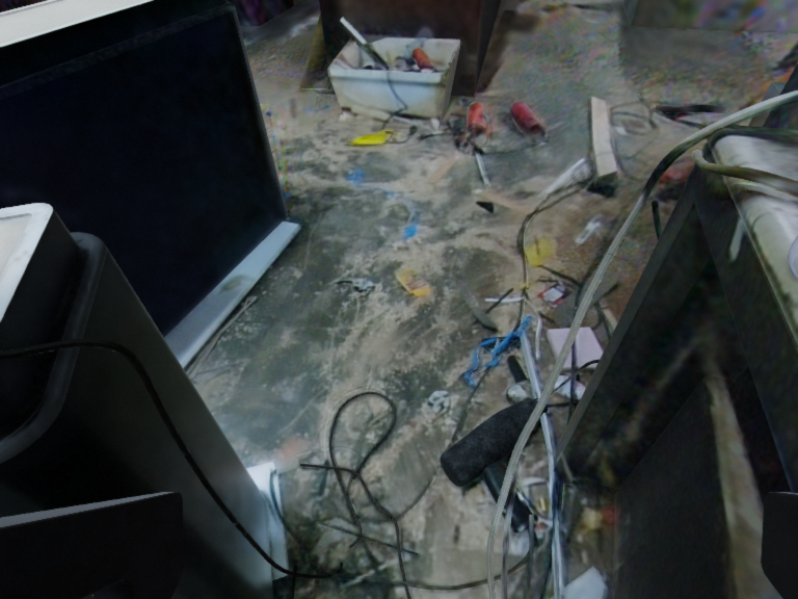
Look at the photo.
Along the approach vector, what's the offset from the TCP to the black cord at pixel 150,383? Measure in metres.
Along where the gripper points, the separation between its tips and the black cord at pixel 150,383 is 0.276 m.
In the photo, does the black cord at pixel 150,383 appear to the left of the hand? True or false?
true
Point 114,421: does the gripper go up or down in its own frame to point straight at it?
In the gripper's frame, the vertical direction toward point 114,421 is down.
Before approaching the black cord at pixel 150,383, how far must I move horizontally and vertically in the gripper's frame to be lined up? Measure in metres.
In the end effector's frame, pointing the fingers straight at the black cord at pixel 150,383 calls for a shift of 0.211 m left and 0.044 m down.
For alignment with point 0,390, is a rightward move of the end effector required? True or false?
false
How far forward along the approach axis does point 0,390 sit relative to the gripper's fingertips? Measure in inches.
The fingertips would draw level with point 0,390 after a forward move of 8.1 in.
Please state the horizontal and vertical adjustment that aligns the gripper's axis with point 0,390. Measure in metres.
Aligning the claw with point 0,390 in the gripper's frame takes 0.266 m left and 0.031 m down.
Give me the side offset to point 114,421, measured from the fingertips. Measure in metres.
Measured left/right from the fingertips, point 114,421 sits 0.251 m left.
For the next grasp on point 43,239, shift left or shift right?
Horizontally, point 43,239 is offset from the gripper to the left.
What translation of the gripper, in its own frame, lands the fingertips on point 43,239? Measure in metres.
The TCP reaches point 43,239 after a tool-frame translation of 0.303 m left, 0.071 m up and 0.293 m forward.
